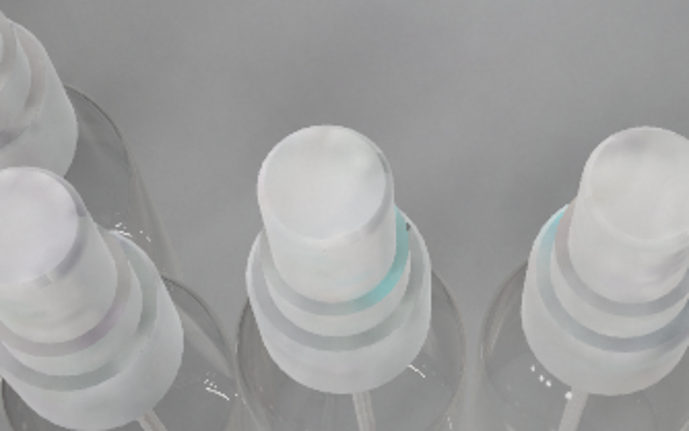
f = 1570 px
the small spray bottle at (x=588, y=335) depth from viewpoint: 17.5 cm
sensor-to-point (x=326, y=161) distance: 15.8 cm
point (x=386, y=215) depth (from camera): 15.7 cm
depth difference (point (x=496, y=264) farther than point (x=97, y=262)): 10.1 cm
